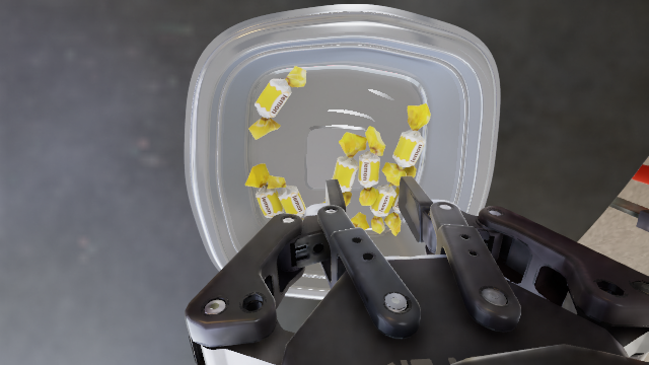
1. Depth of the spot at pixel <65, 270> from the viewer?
approx. 240 mm
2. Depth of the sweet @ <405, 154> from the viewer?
approx. 198 mm
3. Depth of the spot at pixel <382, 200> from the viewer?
approx. 213 mm
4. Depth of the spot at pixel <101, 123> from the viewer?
approx. 196 mm
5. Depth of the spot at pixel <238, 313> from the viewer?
approx. 74 mm
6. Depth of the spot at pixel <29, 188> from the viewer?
approx. 211 mm
